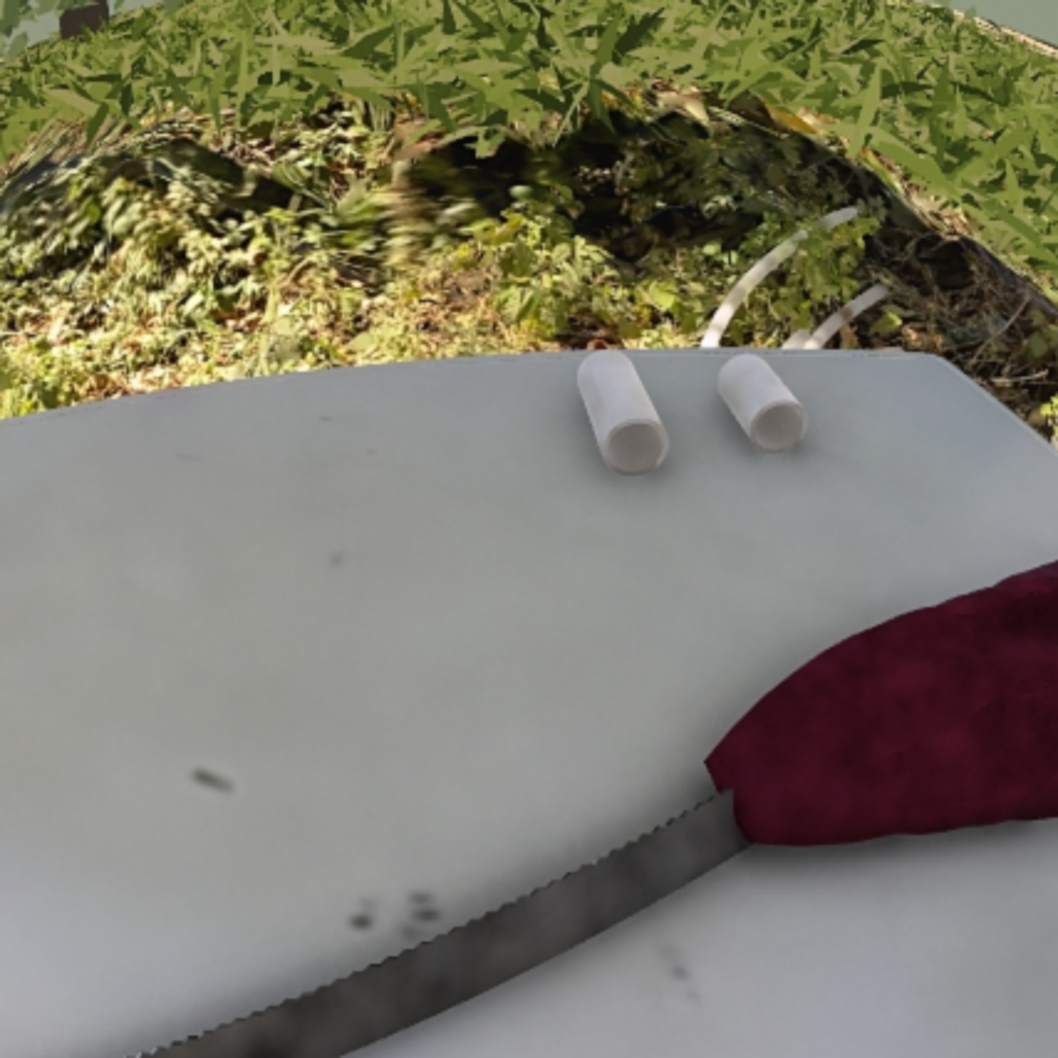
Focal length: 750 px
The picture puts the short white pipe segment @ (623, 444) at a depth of 9 inches.
